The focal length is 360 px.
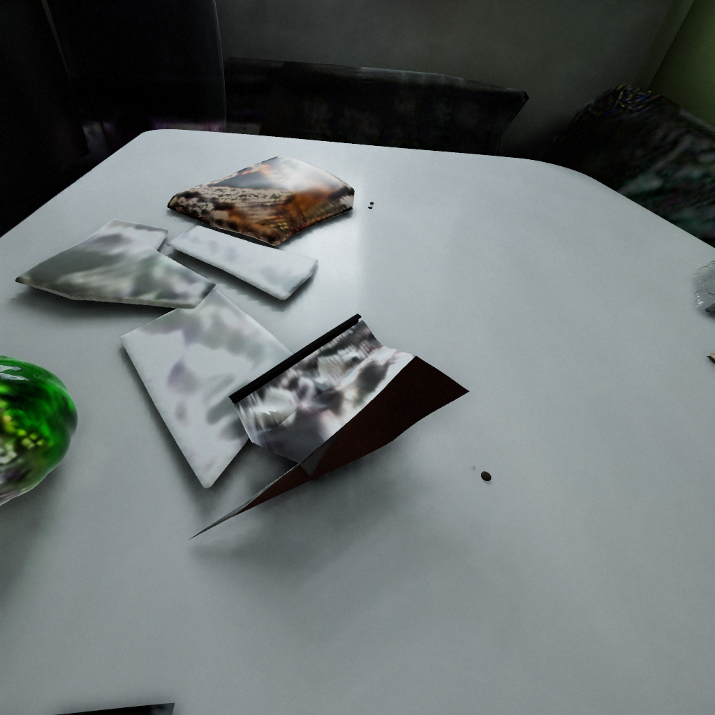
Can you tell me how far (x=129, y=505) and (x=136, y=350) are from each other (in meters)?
0.10

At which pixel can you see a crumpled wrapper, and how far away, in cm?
(343, 379), 20.1 cm

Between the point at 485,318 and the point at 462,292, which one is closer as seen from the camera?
the point at 485,318

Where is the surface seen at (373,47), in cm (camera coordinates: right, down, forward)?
(5.0, -98.2, 114.6)

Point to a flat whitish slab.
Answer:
(175, 359)

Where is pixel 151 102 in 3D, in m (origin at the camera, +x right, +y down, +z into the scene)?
(-0.426, -0.527, 0.748)

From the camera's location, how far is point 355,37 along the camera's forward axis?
3.696 ft

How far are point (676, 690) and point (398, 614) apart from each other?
0.10 meters

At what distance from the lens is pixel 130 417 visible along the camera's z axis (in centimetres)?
18.6

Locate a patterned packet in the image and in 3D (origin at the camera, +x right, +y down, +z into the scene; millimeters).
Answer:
[257, 213], at (-96, -138, 347)

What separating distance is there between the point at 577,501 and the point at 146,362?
242mm

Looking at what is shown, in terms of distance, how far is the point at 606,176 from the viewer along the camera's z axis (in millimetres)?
1074

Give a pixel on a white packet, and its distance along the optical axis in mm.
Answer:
(248, 262), 299 mm

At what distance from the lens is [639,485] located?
0.619 feet

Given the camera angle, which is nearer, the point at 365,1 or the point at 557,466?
the point at 557,466

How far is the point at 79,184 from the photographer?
15.48 inches

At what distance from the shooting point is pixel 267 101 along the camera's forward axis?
105.7 cm

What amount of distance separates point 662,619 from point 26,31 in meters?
1.49

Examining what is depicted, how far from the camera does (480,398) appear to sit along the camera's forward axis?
0.22 metres

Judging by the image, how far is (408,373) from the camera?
180mm

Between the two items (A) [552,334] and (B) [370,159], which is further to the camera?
(B) [370,159]

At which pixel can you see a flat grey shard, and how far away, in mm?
(144, 271), 266 mm
